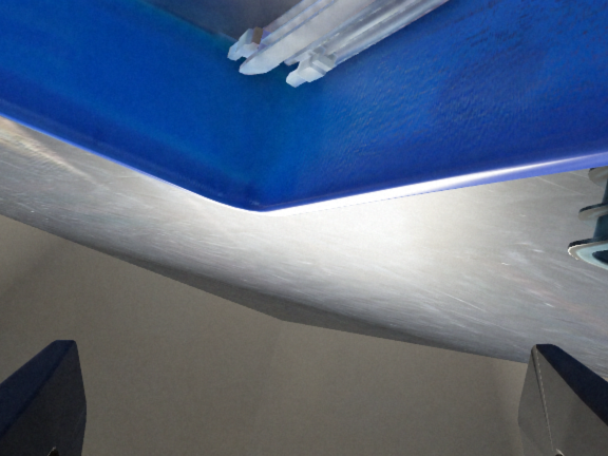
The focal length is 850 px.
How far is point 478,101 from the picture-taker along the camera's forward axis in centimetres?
32.2

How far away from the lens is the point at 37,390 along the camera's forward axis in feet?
0.316

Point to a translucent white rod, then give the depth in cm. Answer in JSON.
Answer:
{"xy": [257, 51], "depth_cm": 44.8}

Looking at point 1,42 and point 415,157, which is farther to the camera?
point 1,42

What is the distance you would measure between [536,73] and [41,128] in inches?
10.70

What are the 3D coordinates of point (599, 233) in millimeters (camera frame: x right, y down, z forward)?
(213, 4, 623)

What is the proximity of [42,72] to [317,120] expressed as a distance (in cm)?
14.9

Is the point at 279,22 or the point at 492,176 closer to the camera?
the point at 492,176

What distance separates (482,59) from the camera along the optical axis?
32.7 centimetres

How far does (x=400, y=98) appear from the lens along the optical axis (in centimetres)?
37.5

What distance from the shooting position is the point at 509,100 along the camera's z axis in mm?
306

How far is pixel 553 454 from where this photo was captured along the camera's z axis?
108 millimetres

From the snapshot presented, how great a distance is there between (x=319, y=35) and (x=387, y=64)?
0.036 meters

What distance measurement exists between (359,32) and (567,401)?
0.308 m

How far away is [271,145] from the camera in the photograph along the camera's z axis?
1.608 feet

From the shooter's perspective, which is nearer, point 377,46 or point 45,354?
point 45,354

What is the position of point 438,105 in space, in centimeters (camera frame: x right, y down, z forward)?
(5.4, -5.0, 34.6)

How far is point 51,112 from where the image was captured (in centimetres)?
45.3
